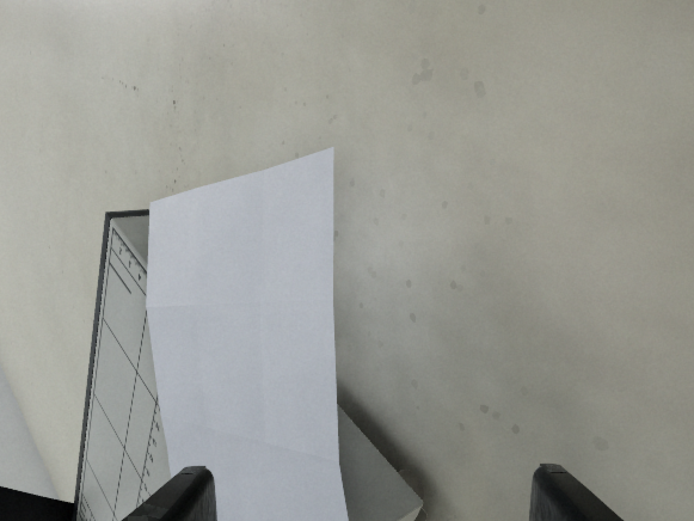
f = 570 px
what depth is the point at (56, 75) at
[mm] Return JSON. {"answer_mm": 390}
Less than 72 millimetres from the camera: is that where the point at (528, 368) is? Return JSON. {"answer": false}
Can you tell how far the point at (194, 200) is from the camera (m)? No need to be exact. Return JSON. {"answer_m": 0.21}
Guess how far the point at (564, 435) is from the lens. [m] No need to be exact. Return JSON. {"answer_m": 0.15}
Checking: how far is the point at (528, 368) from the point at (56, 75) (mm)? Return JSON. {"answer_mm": 370}
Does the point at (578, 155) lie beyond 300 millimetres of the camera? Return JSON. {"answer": false}
